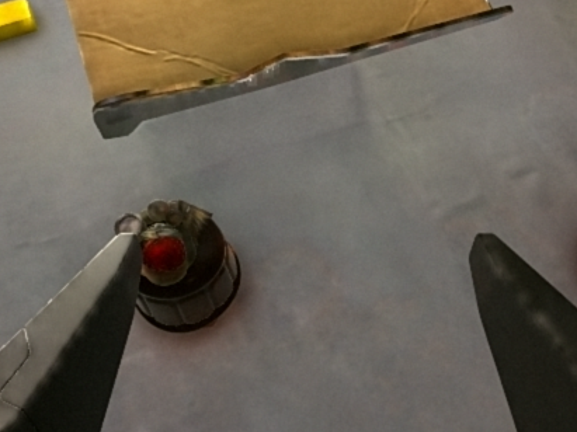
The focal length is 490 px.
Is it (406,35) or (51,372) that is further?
(406,35)

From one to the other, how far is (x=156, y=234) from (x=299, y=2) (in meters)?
0.122

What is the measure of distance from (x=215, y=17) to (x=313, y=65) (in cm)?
4.9

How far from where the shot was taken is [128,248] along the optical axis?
0.121 m

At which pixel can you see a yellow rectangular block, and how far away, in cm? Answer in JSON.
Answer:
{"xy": [10, 27], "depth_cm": 40.3}

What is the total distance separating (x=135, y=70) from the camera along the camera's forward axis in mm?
194

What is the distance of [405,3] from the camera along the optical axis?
213 millimetres

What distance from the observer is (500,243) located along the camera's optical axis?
12.1 cm

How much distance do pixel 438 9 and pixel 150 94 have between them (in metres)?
0.133

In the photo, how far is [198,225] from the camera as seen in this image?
0.247 m

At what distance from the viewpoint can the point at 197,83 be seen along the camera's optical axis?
17.3cm

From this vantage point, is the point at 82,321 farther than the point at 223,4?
No

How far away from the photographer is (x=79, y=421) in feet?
0.342

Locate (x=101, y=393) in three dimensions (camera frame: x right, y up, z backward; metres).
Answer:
(-0.041, -0.039, -0.113)

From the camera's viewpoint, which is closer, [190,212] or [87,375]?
[87,375]

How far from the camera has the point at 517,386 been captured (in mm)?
112

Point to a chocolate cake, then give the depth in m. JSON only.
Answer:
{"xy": [193, 257], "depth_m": 0.238}

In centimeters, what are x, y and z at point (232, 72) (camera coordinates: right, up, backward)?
(-2.3, 5.9, -19.7)

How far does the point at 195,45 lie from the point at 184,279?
4.28 inches
